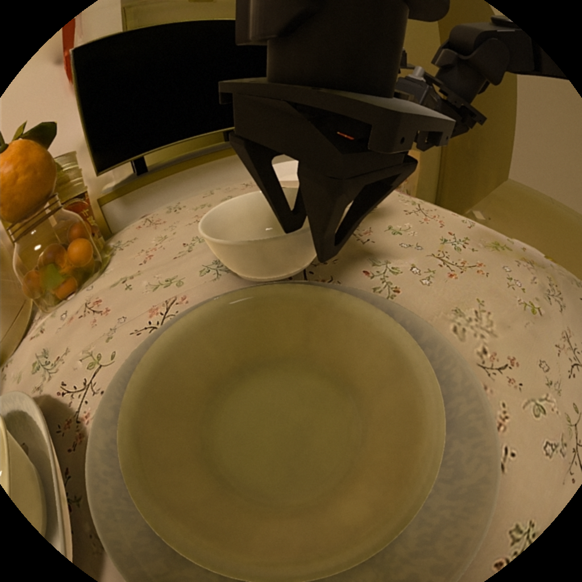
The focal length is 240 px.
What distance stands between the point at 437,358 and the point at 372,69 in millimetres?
119

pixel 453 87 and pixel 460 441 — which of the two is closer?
pixel 460 441

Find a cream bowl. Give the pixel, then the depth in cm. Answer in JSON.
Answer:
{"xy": [338, 413], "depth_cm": 9.4}

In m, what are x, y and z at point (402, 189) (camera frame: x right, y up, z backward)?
(0.318, 0.290, -0.597)

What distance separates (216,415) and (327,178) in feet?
0.354

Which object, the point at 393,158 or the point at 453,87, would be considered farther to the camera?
the point at 453,87

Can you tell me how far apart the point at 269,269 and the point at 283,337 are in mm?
61

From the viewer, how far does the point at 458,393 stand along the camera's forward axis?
7.6 centimetres

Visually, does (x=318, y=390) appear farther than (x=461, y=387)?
Yes

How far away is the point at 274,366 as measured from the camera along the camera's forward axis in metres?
0.115

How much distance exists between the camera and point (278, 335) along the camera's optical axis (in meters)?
0.113

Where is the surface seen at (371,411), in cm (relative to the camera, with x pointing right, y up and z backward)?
(3.3, -4.9, -8.6)

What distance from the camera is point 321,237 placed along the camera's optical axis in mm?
116

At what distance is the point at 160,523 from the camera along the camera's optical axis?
0.037 metres

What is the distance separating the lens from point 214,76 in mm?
274

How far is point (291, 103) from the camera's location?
1.258ft

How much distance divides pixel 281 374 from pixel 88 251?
0.261 meters

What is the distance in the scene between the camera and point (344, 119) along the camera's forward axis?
100 millimetres
